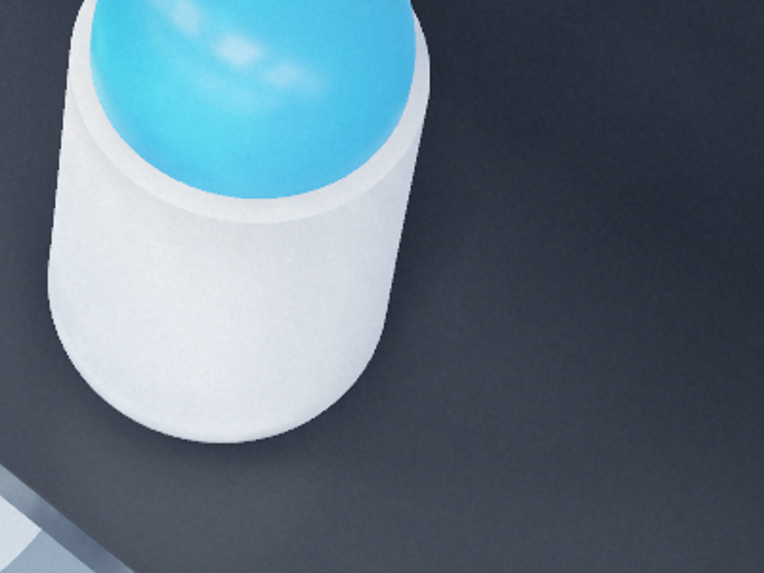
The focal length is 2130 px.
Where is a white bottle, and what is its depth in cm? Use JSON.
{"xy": [302, 170], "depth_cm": 17.0}
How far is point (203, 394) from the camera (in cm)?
19.9
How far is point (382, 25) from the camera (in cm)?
17.1
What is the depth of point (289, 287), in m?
0.18
